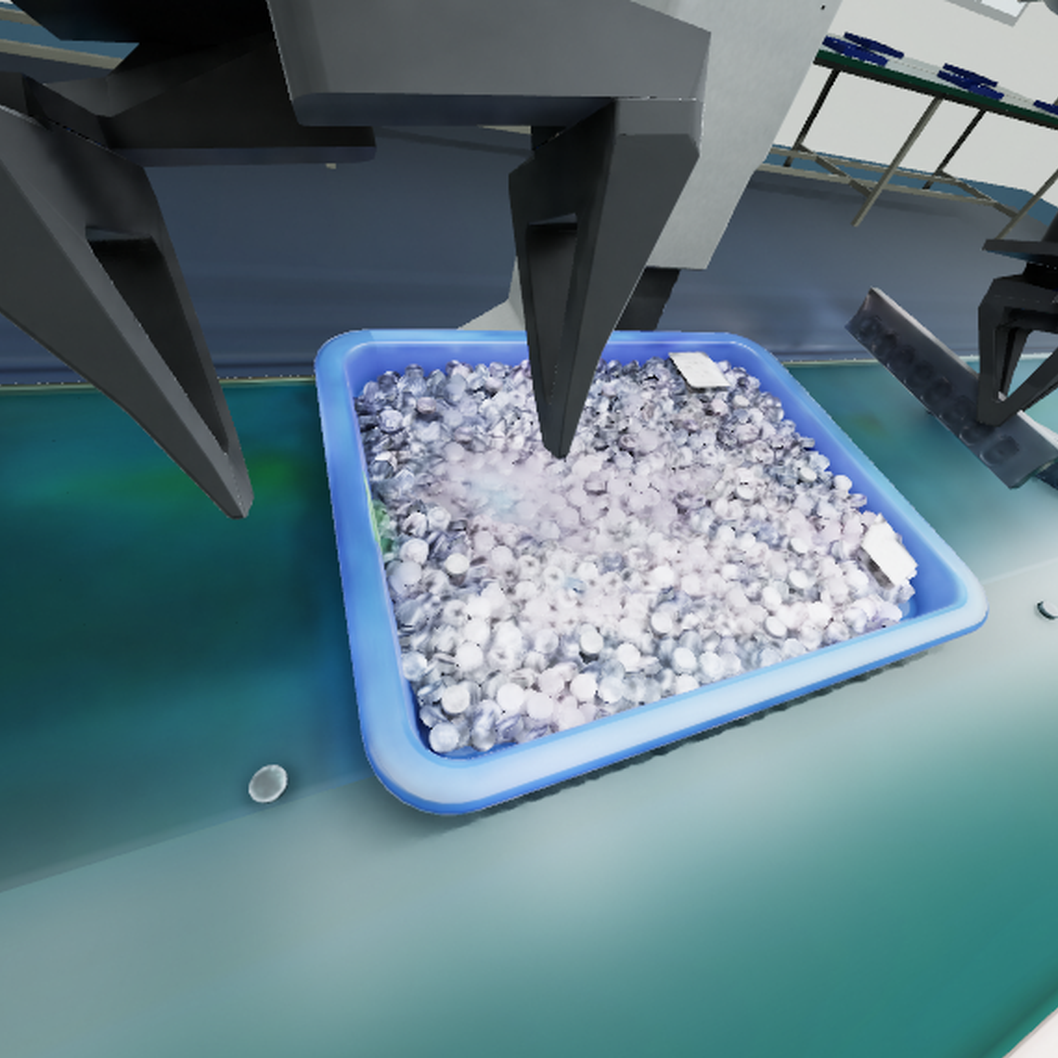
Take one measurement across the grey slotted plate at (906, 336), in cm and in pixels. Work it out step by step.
Actual size ≈ 18.2 cm
Opposite edges: (855, 313), (1041, 471)
Apparent size = √((1041 - 855)² + (471 - 313)²) = 244 px
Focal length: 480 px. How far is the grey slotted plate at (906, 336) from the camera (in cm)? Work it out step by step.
Depth = focal length · actual size / apparent size = 480 · 18.2 / 244 = 35.8 cm
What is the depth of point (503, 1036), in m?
0.154
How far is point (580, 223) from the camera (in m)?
0.102
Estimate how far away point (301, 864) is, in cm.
16.8
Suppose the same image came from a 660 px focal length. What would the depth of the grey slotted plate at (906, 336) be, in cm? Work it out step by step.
Depth = focal length · actual size / apparent size = 660 · 18.2 / 244 = 49.2 cm
